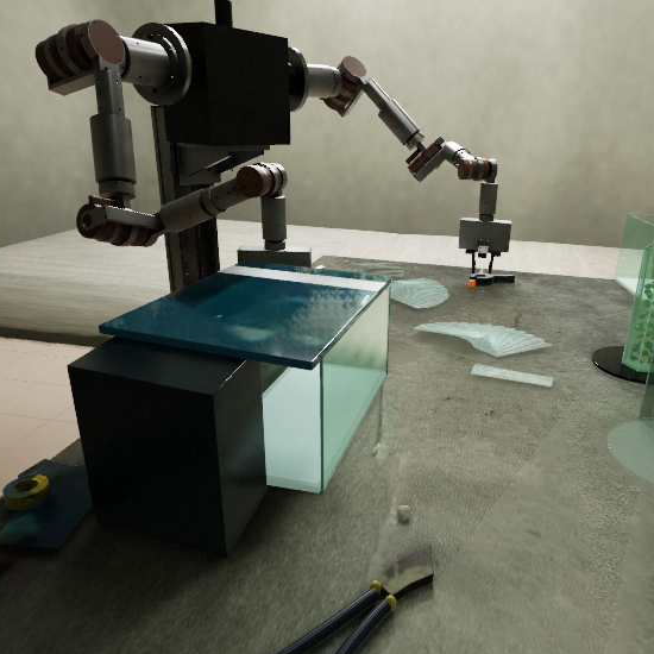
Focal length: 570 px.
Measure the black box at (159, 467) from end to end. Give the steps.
Actual size ≈ 20.7 cm
Edge pixels: (147, 537), (181, 347)
Size in the image = √((181 − 147)² + (537 − 347)²) = 193 px
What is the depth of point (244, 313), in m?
0.70
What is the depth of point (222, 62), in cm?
140.9
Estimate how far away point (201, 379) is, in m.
0.55
